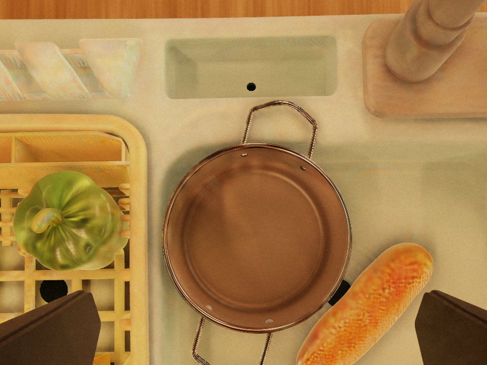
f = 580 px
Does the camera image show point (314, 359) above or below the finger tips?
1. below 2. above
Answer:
1. below
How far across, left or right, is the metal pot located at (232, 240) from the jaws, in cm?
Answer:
1.4 centimeters left
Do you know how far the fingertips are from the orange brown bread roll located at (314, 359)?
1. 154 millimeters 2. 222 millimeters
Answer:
2. 222 millimeters
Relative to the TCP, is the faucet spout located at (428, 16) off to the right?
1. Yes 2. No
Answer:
1. Yes
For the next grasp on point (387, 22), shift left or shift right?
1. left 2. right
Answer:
2. right
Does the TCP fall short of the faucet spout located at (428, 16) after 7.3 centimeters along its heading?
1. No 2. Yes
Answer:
2. Yes
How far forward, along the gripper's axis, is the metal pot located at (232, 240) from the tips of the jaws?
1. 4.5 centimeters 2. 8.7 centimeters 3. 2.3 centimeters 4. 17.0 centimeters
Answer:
4. 17.0 centimeters
